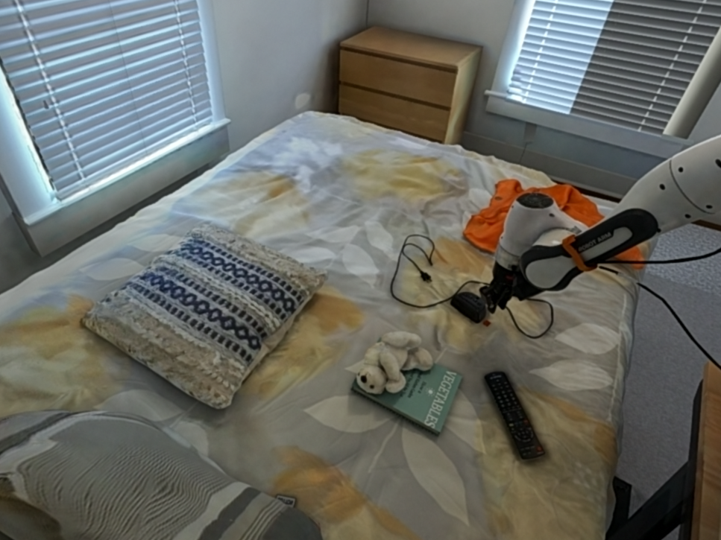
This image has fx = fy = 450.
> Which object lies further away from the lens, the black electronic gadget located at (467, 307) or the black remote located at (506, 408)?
It's the black electronic gadget.
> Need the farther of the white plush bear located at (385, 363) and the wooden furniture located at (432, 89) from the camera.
The wooden furniture is further.
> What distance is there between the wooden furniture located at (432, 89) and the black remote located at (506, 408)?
It's about 218.1 centimeters.
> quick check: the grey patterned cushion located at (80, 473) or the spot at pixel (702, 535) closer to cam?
Should be the grey patterned cushion located at (80, 473).
